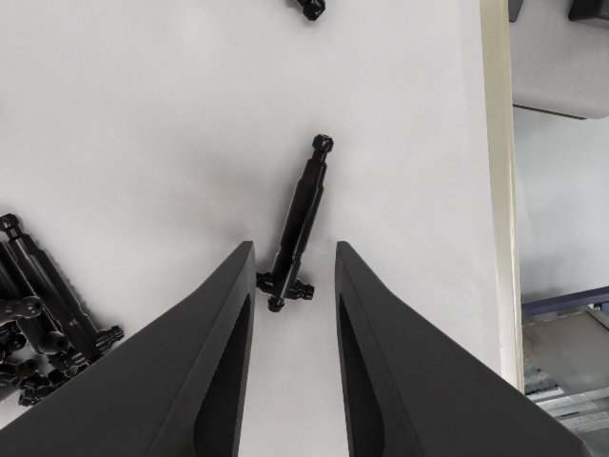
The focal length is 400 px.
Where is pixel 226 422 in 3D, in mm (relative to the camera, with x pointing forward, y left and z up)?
(92, 18, -44)

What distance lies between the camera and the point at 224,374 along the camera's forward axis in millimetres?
97

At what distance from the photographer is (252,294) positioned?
0.362 feet

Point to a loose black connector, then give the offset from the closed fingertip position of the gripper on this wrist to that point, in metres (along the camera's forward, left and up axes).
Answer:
[284, 262], offset (0.003, 0.003, -0.002)

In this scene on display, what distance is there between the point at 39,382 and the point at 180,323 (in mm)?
110

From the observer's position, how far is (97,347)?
0.429 feet

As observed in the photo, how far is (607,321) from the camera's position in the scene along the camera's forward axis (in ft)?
3.32

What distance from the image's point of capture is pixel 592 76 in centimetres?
78.5

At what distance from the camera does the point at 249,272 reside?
10.4 cm

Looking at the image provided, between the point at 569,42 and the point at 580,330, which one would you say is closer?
the point at 569,42

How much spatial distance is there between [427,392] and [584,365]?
3.624ft

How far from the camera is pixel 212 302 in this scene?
0.249ft

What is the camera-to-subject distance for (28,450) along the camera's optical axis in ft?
0.14

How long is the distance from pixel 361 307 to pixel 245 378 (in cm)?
4.5

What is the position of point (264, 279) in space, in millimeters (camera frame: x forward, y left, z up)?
(125, 13, -16)

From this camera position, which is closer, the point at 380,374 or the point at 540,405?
the point at 380,374

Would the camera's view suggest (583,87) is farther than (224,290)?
Yes

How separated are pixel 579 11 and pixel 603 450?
3.426ft
